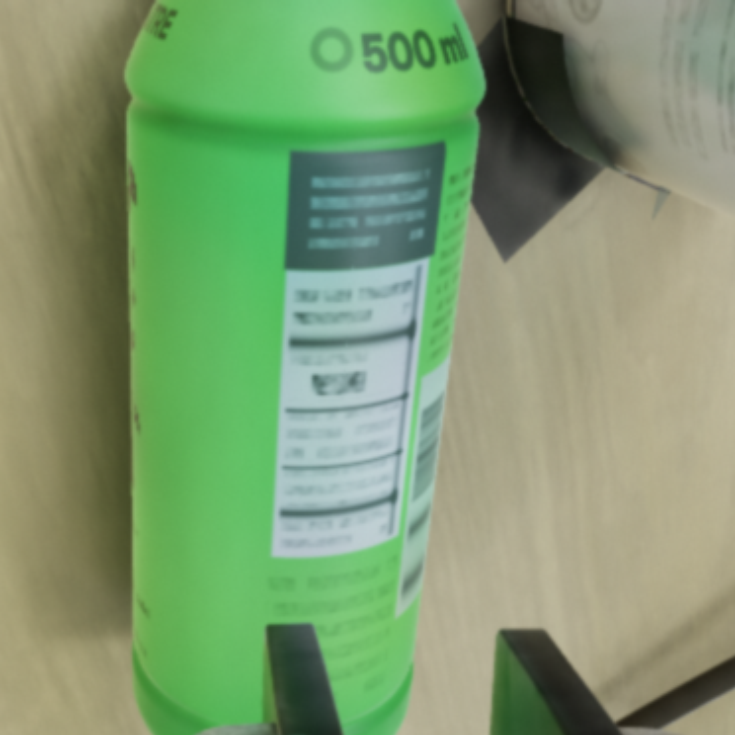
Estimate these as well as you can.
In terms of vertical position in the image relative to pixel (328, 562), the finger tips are further down.
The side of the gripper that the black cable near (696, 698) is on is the right.
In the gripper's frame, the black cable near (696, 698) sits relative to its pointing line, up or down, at 8.8 cm down.
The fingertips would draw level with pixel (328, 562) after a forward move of 5.5 cm.
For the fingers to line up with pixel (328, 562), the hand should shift 0.5 cm to the left.
